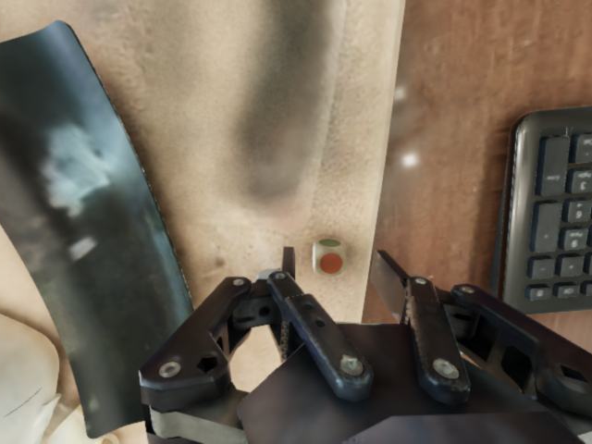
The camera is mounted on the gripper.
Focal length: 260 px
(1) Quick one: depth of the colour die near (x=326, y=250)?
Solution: It's 17.0 centimetres away.
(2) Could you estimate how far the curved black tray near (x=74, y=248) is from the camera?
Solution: It's roughly 18.1 centimetres from the lens.
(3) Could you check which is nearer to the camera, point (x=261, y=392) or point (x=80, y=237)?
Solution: Point (x=261, y=392).
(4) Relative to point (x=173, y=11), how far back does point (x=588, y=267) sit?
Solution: The gap is 3.4 centimetres.
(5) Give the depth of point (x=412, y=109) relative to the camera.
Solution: About 17.5 centimetres.
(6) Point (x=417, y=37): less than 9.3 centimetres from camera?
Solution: no
